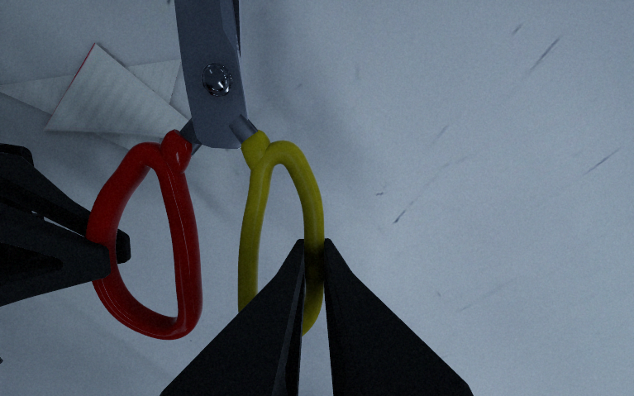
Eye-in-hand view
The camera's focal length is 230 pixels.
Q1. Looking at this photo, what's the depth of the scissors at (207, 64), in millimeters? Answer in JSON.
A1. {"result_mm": 83}

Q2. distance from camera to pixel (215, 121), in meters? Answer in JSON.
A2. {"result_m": 0.089}

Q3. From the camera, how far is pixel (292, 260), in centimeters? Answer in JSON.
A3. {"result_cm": 8.7}

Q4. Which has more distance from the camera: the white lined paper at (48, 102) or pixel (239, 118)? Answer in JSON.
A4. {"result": "white lined paper at (48, 102)"}

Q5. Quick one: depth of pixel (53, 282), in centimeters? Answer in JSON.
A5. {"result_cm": 10.0}

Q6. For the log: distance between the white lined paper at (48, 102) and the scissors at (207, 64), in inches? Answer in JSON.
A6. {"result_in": 8.4}

